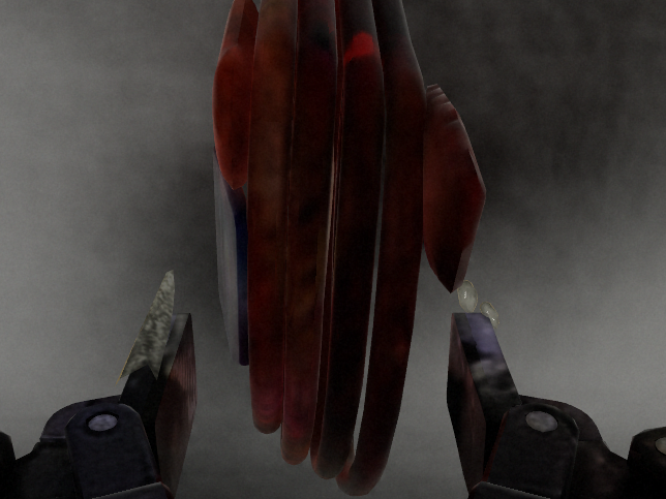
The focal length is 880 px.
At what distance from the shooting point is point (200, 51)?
26.0cm

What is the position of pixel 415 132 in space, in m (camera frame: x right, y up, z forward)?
(0.013, 0.018, 0.137)

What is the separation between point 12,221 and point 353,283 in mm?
193

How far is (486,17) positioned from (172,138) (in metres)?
0.10

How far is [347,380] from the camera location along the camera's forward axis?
6.17 inches

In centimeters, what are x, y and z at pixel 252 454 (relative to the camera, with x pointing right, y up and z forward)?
(-3.5, -9.0, 38.4)

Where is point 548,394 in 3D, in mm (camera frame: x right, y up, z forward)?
(89, -60, 362)

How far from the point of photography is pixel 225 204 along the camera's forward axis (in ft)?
0.51

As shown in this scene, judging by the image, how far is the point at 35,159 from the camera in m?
0.28

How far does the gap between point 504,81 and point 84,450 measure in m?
0.18

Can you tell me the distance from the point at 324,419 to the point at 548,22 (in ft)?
0.48

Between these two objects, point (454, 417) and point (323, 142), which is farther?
point (454, 417)

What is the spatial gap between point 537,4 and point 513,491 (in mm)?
175

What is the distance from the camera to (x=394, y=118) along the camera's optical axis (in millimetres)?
138

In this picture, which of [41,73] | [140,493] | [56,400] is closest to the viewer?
[140,493]

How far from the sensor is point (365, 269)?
14.3cm

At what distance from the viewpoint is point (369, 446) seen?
166 millimetres

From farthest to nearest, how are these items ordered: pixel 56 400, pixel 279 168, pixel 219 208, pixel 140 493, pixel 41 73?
pixel 56 400, pixel 41 73, pixel 219 208, pixel 279 168, pixel 140 493

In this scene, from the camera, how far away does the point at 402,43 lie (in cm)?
15.8

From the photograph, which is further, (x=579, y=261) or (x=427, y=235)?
(x=579, y=261)

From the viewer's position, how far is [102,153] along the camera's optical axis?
0.926 feet

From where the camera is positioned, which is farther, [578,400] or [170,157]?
[578,400]

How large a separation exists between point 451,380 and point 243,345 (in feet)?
0.14
